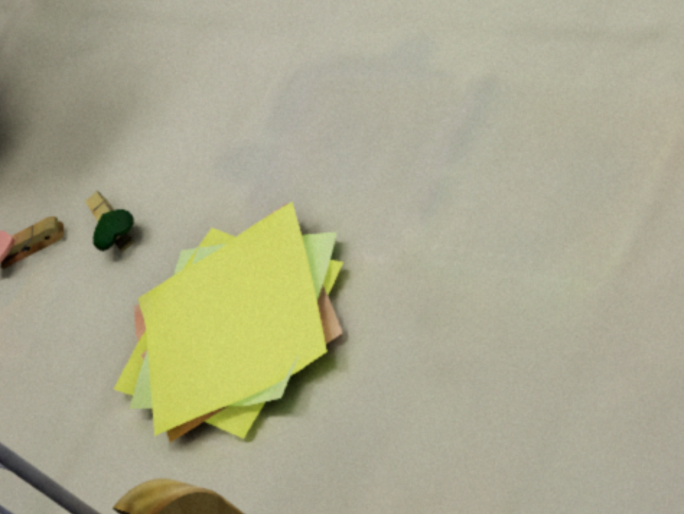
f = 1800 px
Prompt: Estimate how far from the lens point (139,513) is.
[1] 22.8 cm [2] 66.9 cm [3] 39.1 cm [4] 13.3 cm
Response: [3] 39.1 cm

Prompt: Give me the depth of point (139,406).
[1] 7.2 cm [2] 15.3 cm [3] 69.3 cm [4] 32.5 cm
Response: [3] 69.3 cm

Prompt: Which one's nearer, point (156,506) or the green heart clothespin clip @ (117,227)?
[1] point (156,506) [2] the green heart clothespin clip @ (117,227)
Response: [1] point (156,506)

